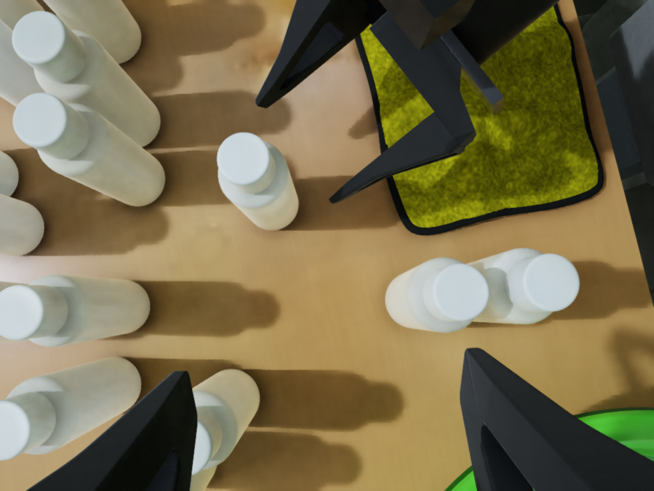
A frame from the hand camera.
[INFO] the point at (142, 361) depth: 14.7 inches.
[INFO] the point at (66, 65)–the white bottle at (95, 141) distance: 1.5 inches.
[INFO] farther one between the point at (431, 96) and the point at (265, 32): The point at (265, 32).
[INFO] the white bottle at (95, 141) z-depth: 11.0 inches.
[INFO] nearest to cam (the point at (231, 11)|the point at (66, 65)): The point at (66, 65).
